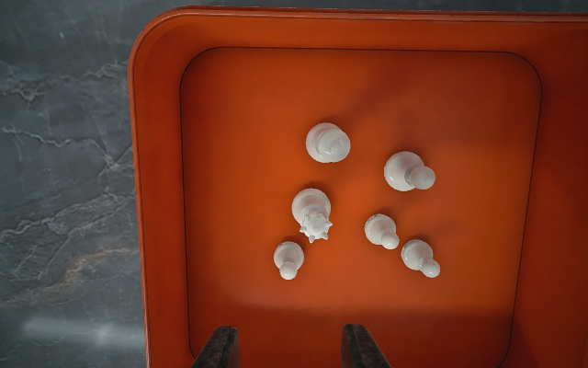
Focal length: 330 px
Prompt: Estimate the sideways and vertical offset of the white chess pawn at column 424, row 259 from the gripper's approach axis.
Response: 0.066 meters to the right and 0.021 meters down

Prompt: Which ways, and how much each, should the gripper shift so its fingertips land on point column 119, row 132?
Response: 0.089 meters to the left, 0.031 meters up and 0.103 meters forward

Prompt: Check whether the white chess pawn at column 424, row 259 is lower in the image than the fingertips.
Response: no

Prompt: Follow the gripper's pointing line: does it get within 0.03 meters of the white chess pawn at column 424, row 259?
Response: no

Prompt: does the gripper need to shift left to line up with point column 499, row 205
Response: no

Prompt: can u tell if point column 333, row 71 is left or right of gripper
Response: right

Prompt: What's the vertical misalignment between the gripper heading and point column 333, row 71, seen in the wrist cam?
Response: 0.061 meters up

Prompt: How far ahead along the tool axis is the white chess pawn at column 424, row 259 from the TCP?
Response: 0.061 meters

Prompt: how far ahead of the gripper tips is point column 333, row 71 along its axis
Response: 0.107 meters

